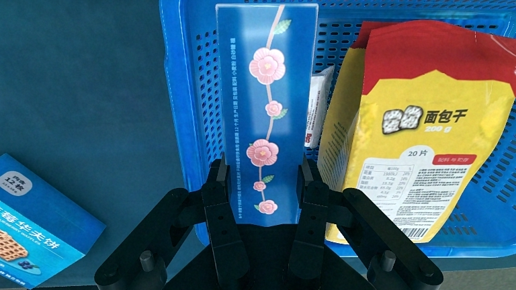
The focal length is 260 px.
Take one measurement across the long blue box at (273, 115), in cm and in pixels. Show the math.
True size ≈ 5.0 cm
Opposite edges: (221, 115), (307, 115)
Apparent size = 307 - 221 = 86 px
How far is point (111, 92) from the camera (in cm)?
29.7
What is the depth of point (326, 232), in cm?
24.5
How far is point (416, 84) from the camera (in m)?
0.163
